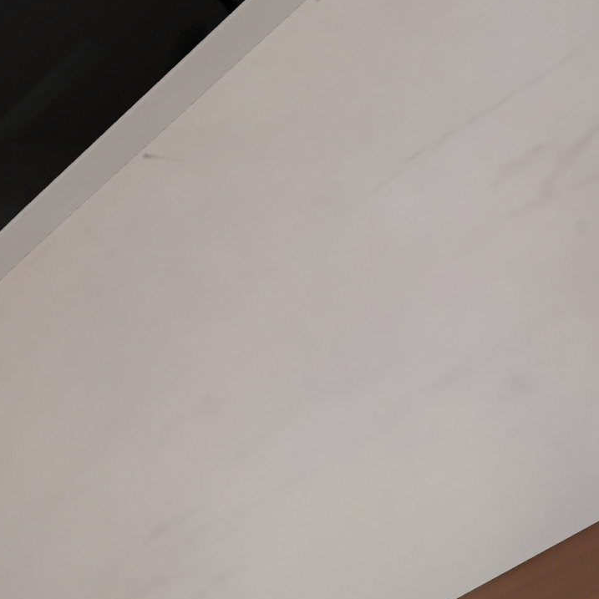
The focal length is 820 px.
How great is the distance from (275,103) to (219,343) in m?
0.153

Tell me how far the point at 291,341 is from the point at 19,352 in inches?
7.75

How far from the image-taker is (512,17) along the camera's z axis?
456mm

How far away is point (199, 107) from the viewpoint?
0.513 meters

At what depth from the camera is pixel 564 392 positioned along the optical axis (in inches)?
18.70

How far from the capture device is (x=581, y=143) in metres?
0.455

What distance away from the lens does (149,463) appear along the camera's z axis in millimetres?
559

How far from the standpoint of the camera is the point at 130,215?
0.536 m

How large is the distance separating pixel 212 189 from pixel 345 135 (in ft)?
0.295

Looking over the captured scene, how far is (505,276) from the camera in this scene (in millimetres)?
476

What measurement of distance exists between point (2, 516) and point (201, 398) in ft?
0.619

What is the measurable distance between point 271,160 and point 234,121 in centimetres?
3.3

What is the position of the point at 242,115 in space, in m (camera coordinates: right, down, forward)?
(-0.034, -0.110, 0.506)

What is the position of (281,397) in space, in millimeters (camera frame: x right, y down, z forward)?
(-11, 63, 525)

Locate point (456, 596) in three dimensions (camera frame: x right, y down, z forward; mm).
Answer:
(102, 192, 511)

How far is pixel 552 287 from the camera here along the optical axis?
0.469 meters

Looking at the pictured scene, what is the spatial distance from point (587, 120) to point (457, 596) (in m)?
0.301

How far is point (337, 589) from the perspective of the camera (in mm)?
534
